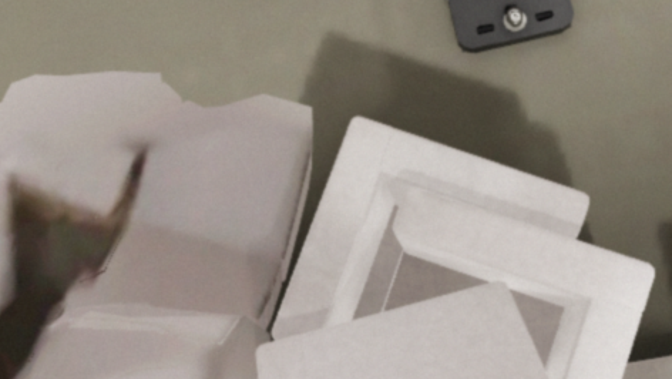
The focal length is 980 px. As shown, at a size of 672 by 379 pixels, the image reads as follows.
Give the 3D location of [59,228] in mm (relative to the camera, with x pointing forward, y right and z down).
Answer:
(562, -158, 22)

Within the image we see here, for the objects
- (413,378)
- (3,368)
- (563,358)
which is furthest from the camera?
(3,368)

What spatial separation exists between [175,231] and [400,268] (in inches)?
4.97

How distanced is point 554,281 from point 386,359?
8.2 centimetres

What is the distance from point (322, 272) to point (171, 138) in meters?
0.148

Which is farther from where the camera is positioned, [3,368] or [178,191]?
[178,191]

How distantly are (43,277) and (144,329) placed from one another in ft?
0.362

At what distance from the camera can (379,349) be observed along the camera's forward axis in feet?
1.391

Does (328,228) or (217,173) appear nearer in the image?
(328,228)

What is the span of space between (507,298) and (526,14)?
212mm

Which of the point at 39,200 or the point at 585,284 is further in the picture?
the point at 39,200

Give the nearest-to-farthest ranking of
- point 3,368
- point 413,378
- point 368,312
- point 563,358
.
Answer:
point 413,378 → point 563,358 → point 3,368 → point 368,312

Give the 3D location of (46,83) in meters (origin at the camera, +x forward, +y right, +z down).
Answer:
(0.565, -0.166, -0.061)

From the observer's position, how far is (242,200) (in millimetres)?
545

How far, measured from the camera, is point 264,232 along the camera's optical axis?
54.0cm

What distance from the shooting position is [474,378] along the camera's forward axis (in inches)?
15.69

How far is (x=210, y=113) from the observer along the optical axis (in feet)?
1.833

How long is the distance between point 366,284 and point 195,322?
0.115 metres

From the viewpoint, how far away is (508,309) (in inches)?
16.74

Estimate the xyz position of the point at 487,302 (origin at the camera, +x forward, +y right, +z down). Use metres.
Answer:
(0.432, 0.067, 0.050)

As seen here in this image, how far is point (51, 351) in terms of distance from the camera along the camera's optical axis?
0.490 m

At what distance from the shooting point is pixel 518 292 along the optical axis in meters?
0.516

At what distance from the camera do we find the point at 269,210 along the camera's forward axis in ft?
1.778
